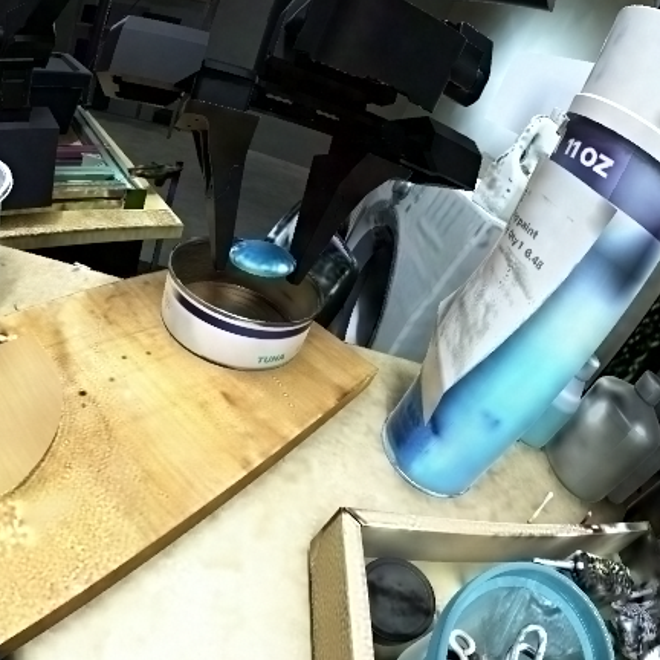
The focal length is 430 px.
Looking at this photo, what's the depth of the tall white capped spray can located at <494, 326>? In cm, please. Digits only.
16.9
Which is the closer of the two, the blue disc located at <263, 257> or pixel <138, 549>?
pixel <138, 549>
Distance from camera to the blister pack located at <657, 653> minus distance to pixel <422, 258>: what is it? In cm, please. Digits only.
-65.1
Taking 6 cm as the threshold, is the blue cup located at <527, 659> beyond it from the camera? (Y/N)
Y
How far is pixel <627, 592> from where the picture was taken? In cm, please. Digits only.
16.5
